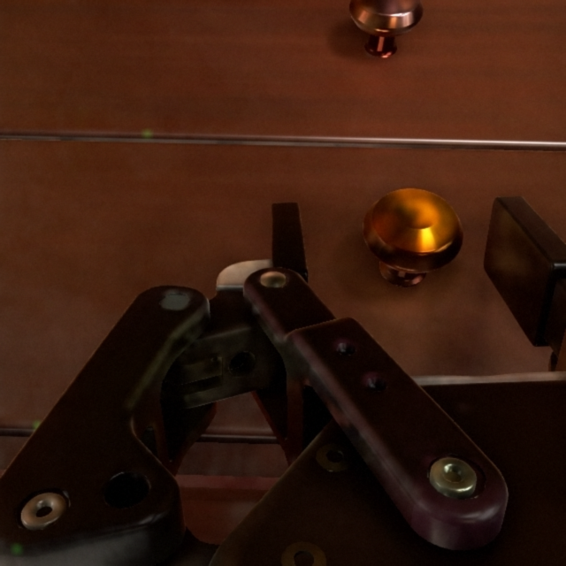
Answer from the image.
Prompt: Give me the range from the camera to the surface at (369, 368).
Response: 9.1 centimetres.

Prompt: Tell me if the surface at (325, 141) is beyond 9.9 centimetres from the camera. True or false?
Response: True.

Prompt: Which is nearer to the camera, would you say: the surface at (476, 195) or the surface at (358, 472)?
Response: The surface at (358, 472).

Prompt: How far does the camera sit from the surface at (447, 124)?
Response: 21.8 centimetres.

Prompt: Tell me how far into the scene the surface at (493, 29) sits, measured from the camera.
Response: 24.8 centimetres.

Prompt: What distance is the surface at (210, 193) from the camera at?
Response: 20.0 centimetres.

